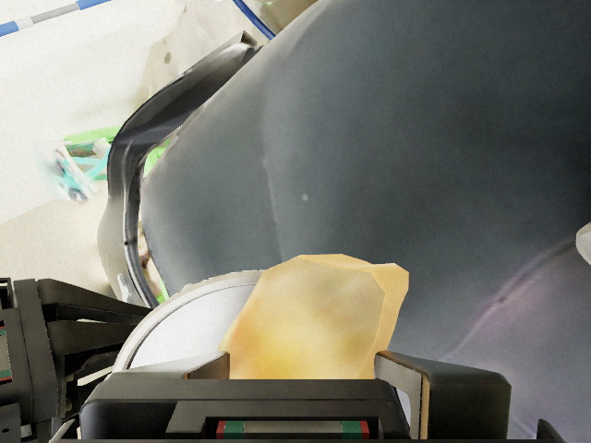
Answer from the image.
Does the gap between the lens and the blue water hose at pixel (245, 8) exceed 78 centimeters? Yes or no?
Yes
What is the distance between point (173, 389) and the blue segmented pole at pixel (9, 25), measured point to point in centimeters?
It comes to 170 centimeters.
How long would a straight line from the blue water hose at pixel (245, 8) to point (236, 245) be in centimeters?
My estimate is 127 centimeters.
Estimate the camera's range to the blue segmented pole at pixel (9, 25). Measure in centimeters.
Looks like 150 centimeters.
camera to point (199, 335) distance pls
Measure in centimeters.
Somewhere near 20 centimeters.
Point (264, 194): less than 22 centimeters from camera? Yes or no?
No
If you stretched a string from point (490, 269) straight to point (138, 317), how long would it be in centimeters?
18 centimeters or so.
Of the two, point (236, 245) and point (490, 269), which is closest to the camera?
Closer: point (490, 269)
